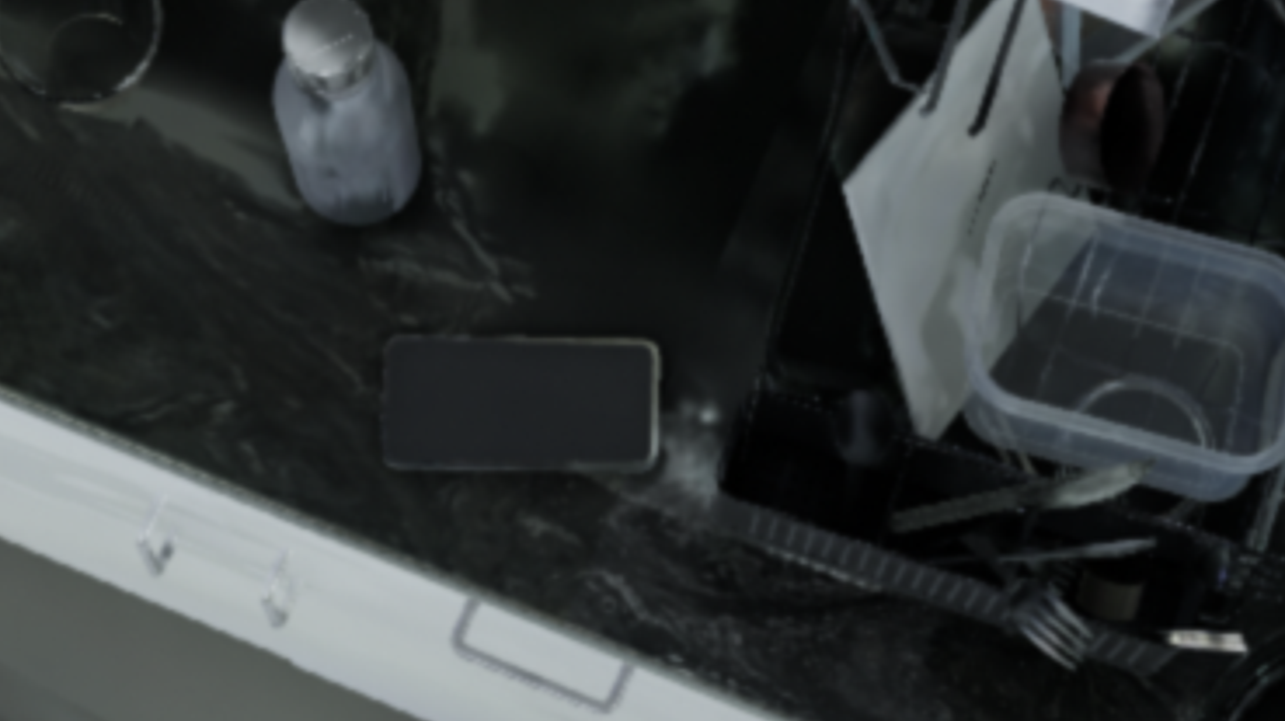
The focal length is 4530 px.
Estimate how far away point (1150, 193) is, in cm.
251.2
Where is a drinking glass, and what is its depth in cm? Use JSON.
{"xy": [53, 15], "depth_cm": 251.7}
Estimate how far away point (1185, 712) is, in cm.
244.7
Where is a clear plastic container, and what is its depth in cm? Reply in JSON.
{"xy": [1126, 318], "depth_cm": 240.5}
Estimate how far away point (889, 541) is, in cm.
240.1
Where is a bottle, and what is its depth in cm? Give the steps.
Location: (336, 109)
Edges: (279, 119), (410, 97)
Apparent size = √((410 − 279)² + (119 − 97)²) = 133 px
Physical size ≈ 6.9 cm
Depth = focal length × physical size ÷ apparent size = 4530 × 6.9 ÷ 133 = 235.0 cm
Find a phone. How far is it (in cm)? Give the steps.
Location: (583, 412)
Edges: (383, 402), (658, 402)
Apparent size = 658 − 383 = 275 px
Physical size ≈ 15.0 cm
Depth = focal length × physical size ÷ apparent size = 4530 × 15.0 ÷ 275 = 247.1 cm
